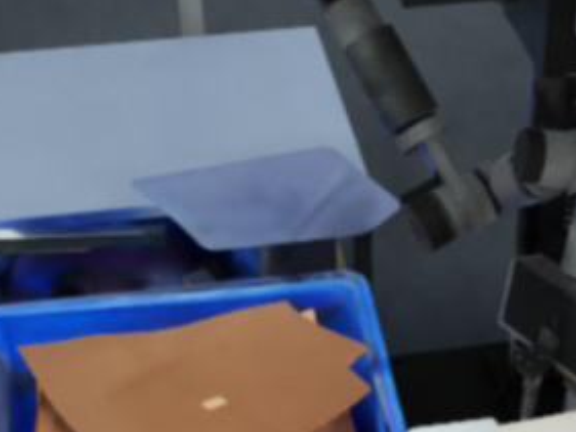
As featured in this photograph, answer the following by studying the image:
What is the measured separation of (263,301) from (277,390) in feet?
0.649

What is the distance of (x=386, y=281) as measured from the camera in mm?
3080

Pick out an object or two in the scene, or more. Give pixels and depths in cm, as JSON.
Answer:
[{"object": "brown panel", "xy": [216, 371], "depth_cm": 176.9}]

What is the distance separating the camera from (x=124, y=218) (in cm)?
242.6

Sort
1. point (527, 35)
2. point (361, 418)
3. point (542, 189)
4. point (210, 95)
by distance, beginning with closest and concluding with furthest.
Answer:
1. point (542, 189)
2. point (527, 35)
3. point (361, 418)
4. point (210, 95)

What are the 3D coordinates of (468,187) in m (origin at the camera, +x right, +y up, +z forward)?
(0.202, 0.032, 1.561)

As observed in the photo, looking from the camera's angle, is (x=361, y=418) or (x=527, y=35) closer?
(x=527, y=35)

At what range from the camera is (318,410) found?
5.550 feet

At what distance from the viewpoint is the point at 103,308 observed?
6.167 ft

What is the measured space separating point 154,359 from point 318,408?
0.766 feet

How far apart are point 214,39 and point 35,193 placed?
2.123 feet

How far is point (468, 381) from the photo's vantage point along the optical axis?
7.463ft

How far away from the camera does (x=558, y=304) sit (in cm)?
137.3

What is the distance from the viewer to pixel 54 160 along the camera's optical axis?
100.76 inches

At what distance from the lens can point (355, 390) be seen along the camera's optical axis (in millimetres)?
1709

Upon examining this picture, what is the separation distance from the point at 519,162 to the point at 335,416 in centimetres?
49.4

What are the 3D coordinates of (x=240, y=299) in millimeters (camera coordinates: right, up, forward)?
(-64, -114, 1896)

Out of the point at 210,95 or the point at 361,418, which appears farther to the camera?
the point at 210,95
